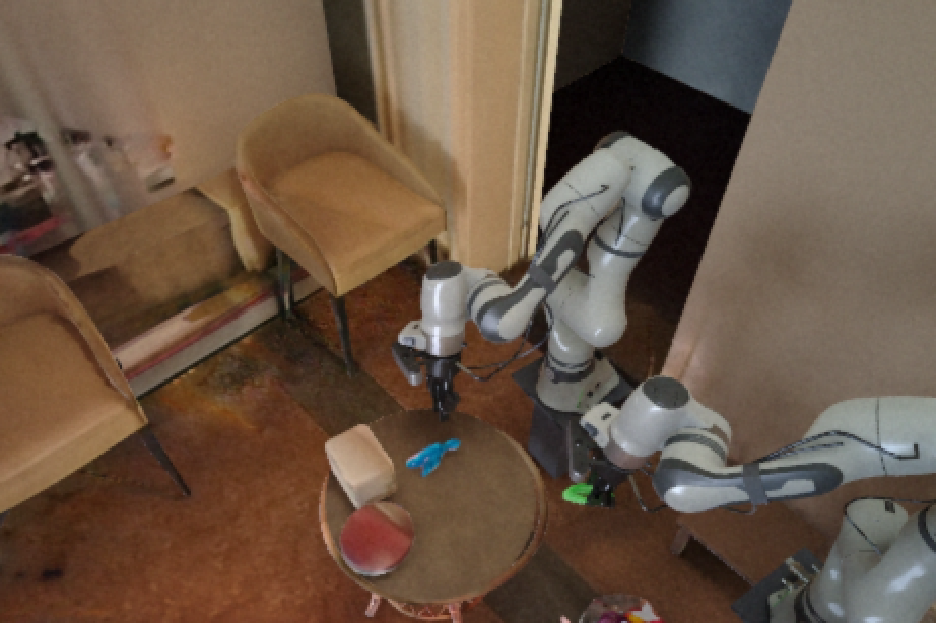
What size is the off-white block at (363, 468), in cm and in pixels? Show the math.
Real span: about 16.1 cm
Edge pixels: (343, 433), (380, 498)
Span in pixels = sqrt((380 - 343)^2 + (498 - 433)^2) = 75 px
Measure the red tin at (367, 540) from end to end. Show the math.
Real span: about 14.9 cm
Edge pixels: (341, 547), (413, 529)
Span in pixels = sqrt((413 - 341)^2 + (547 - 529)^2) = 74 px
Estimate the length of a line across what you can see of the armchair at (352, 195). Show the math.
Real span: about 58.5 cm
Edge pixels: (278, 274), (397, 148)
Span in pixels = sqrt((397 - 278)^2 + (274 - 148)^2) = 173 px
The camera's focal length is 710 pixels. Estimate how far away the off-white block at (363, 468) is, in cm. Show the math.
Depth = focal length * real span / span in pixels = 710 * 16.1 / 75 = 152.4 cm
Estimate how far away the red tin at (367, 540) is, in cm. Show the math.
Depth = focal length * real span / span in pixels = 710 * 14.9 / 74 = 143.0 cm
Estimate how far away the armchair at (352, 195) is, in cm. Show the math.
Depth = focal length * real span / span in pixels = 710 * 58.5 / 173 = 240.1 cm
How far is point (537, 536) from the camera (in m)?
1.478
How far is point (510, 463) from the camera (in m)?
1.599
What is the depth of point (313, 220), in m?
2.162
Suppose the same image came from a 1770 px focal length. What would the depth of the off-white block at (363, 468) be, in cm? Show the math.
Depth = focal length * real span / span in pixels = 1770 * 16.1 / 75 = 380.0 cm
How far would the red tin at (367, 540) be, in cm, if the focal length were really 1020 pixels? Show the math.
Depth = focal length * real span / span in pixels = 1020 * 14.9 / 74 = 205.4 cm
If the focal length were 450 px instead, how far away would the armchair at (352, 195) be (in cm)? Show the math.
Depth = focal length * real span / span in pixels = 450 * 58.5 / 173 = 152.2 cm
